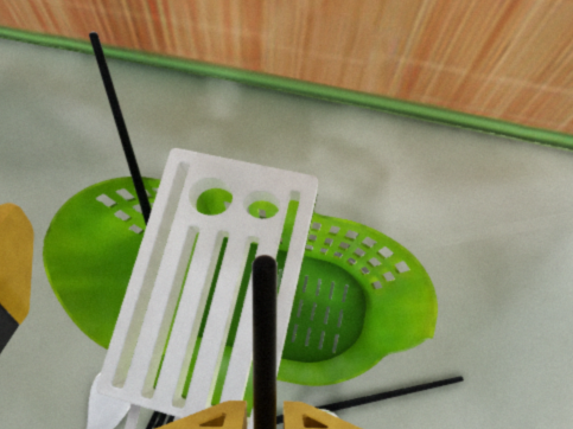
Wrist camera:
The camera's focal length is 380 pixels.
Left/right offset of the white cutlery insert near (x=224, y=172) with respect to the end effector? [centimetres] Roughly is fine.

left 2 cm

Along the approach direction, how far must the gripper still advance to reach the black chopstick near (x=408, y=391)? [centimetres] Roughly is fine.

around 20 cm

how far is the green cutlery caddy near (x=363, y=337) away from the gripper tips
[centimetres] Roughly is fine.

around 25 cm

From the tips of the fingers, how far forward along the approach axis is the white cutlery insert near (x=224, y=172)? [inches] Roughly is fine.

around 4 in

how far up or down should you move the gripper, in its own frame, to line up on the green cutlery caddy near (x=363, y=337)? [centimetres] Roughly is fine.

down 12 cm

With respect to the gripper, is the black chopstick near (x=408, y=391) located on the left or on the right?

right

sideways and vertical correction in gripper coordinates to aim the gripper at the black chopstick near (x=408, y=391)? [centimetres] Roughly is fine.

right 12 cm / down 17 cm

